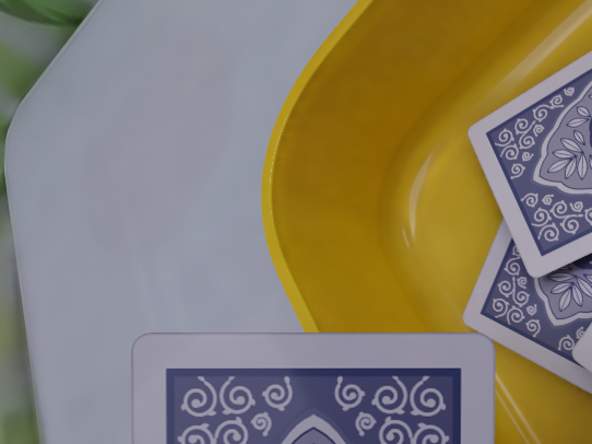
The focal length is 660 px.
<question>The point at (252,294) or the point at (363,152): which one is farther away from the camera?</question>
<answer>My answer is the point at (252,294).</answer>
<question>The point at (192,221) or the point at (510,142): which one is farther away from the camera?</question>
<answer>My answer is the point at (192,221).</answer>
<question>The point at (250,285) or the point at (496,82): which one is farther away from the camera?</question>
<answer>My answer is the point at (250,285).</answer>
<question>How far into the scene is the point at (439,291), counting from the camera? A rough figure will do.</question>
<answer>Roughly 0.23 m from the viewpoint.</answer>
